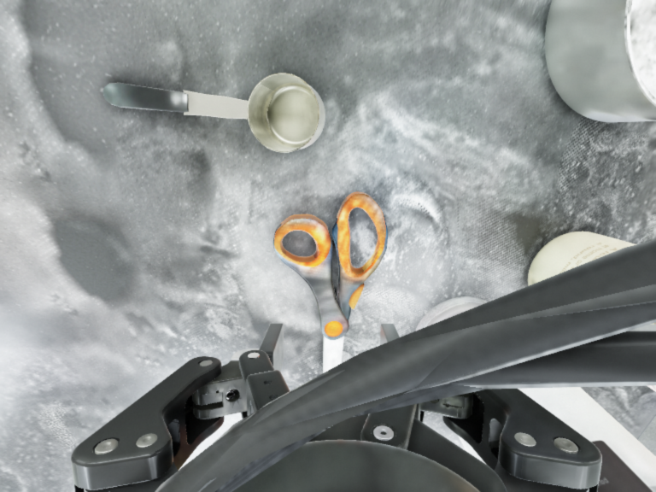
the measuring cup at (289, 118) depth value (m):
0.22
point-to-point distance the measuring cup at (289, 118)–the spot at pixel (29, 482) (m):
0.37
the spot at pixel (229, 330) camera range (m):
0.27
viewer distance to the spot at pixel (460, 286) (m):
0.28
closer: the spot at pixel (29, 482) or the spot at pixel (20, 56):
spot at pixel (20, 56)
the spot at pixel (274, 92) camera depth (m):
0.21
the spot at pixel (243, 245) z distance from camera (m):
0.25
